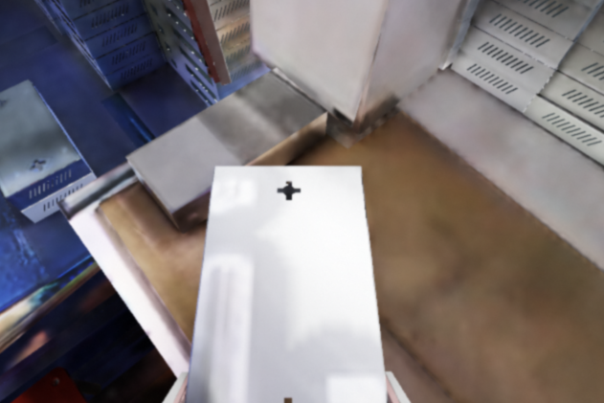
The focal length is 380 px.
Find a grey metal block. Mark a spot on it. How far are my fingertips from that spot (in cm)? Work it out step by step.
Where the fingertips would meet: pixel (286, 391), depth ≈ 19.4 cm
Grey metal block: pixel (192, 150), depth ≈ 33.5 cm
Forward = object depth - fingertip depth = 33.5 - 19.4 = 14.1 cm
Right of the fingertips ≈ -8.2 cm
Down from the fingertips ≈ -15.8 cm
Distance = √(forward² + right² + down²) = √(14.1² + (-8.2)² + (-15.8)²) = 22.7 cm
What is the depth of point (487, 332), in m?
0.305
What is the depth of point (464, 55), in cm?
41.0
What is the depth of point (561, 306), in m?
0.313
